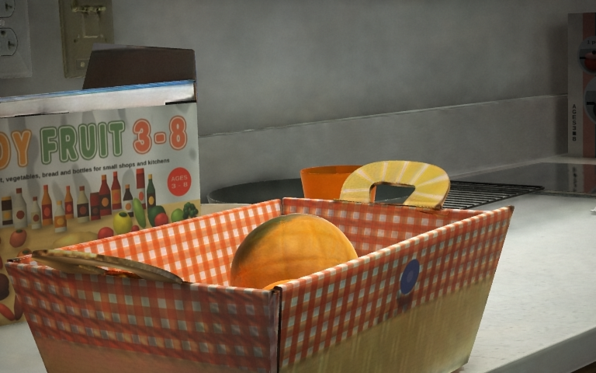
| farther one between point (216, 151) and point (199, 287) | Point (216, 151). |
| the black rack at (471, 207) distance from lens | 144 centimeters. |
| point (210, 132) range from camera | 145 centimeters. |
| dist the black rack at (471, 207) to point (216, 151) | 32 centimeters. |
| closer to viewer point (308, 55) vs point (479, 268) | Point (479, 268). |
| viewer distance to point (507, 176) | 173 centimeters. |
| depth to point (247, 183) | 147 centimeters. |
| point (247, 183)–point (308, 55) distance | 21 centimeters. |
